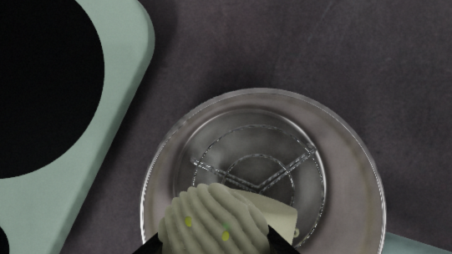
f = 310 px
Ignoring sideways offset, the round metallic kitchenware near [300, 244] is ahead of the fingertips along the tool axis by 7.5 centimeters.
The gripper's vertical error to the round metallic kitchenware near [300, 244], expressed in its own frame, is 6.1 centimeters down.
